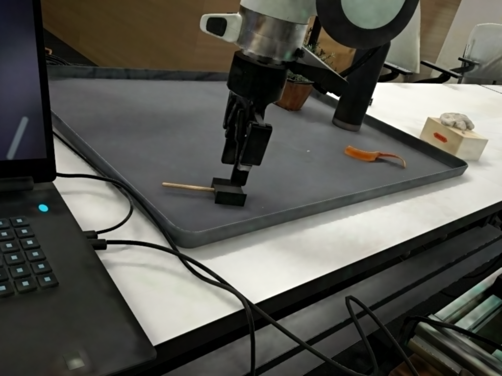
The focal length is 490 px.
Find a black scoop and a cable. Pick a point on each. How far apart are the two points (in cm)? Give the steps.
Black scoop: at (231, 198), depth ≈ 69.8 cm
Cable: at (277, 326), depth ≈ 50.1 cm
Difference in the image plane ≈ 13.8 cm
Depth difference = 69.8 - 50.1 = 19.7 cm
Straight-line distance = √(difference in the image plane² + depth difference²) = √(13.8² + 19.7²) = 24.1 cm
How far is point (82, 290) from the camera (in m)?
0.451
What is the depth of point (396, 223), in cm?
79.6
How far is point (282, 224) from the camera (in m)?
0.697
